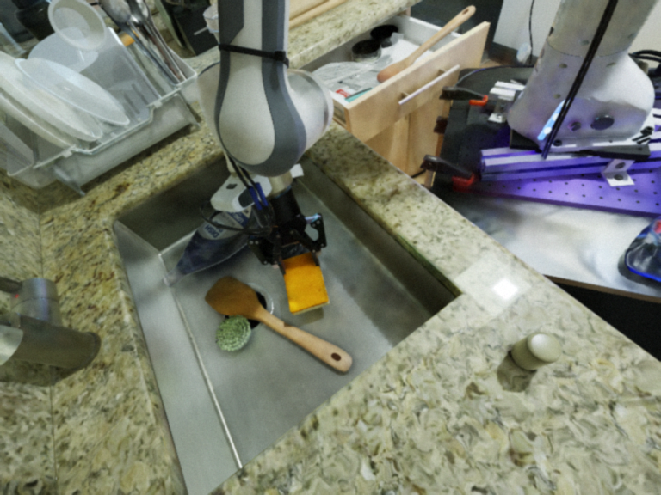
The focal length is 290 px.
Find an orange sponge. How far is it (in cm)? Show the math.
Position in the image: (309, 286)
Endpoints: (285, 287), (323, 277)
Size in pixels = sqrt((323 - 285)^2 + (287 - 277)^2) = 39 px
Real size: about 7.2 cm
Distance = focal length * real size / size in pixels = 290 * 7.2 / 39 = 53.5 cm
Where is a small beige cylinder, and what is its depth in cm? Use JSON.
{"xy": [539, 350], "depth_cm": 27.3}
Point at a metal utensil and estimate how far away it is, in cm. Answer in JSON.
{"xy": [125, 27], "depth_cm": 58.4}
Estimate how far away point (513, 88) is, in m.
0.631
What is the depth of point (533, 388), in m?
0.298
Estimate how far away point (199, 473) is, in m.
0.356
